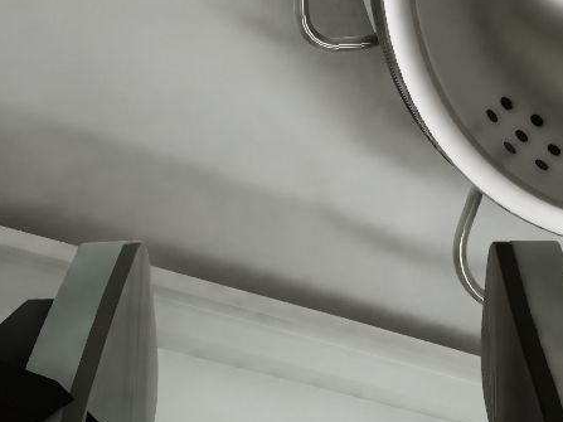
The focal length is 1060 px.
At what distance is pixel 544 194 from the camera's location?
17.0cm

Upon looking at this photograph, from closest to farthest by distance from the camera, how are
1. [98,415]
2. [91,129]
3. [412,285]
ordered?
1. [98,415]
2. [91,129]
3. [412,285]

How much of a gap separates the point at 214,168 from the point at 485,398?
9.8 cm

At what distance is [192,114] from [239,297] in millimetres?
39

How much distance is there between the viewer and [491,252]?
11.3cm

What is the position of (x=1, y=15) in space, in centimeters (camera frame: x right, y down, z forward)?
(-4.9, -3.4, 19.1)

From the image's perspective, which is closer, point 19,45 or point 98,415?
point 98,415

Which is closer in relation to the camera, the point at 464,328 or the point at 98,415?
the point at 98,415

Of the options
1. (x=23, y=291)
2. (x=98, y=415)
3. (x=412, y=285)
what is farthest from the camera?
(x=412, y=285)

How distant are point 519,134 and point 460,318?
0.056m

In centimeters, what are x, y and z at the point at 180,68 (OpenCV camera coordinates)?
(-1.9, -2.6, 19.9)

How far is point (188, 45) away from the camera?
0.648 ft

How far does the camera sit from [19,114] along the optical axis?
0.645ft

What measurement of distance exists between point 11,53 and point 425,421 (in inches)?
4.50

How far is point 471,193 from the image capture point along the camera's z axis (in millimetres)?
173

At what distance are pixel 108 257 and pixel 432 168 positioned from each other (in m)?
0.115

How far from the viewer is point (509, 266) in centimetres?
10.7

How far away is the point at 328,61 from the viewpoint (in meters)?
0.203

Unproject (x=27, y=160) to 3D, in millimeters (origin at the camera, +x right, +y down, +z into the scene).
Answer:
(-47, -9, 200)

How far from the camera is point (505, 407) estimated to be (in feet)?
0.326

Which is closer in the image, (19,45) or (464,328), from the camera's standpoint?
(19,45)

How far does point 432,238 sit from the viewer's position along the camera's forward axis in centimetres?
21.9
